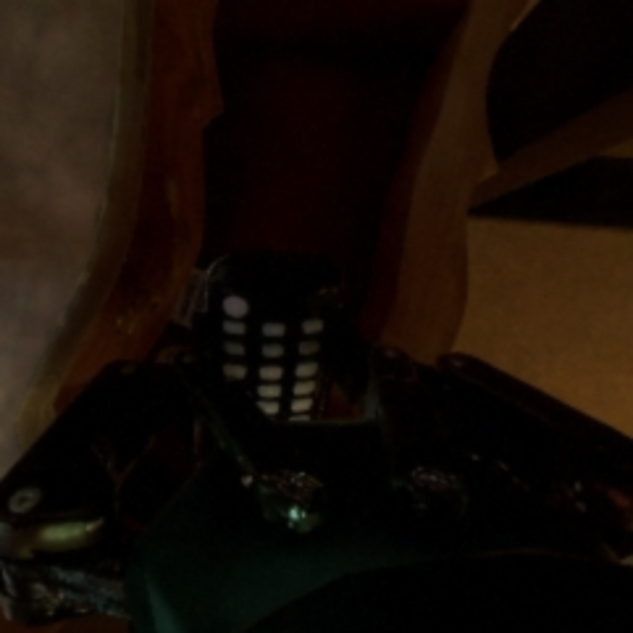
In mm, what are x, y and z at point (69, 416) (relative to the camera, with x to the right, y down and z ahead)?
(-61, 24, 81)

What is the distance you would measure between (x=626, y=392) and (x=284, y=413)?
2.407 ft

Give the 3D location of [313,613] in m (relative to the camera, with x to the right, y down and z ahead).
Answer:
(-0.002, 0.028, 0.040)

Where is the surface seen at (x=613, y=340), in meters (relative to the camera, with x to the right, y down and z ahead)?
(0.393, 0.030, 0.752)

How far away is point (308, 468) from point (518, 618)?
0.042m

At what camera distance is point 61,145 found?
9.9 cm

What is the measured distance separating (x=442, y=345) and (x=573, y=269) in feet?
1.811

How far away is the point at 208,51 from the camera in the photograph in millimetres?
201

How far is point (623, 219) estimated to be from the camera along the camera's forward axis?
0.579 metres

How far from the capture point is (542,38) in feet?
0.985

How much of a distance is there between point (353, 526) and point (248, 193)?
0.975 feet

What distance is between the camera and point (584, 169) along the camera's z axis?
1.869 ft

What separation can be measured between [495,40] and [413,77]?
0.280ft

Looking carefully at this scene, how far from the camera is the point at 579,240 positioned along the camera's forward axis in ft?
2.410

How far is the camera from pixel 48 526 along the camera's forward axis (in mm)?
58

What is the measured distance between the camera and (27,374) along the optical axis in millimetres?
103

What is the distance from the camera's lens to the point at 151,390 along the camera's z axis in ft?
0.343
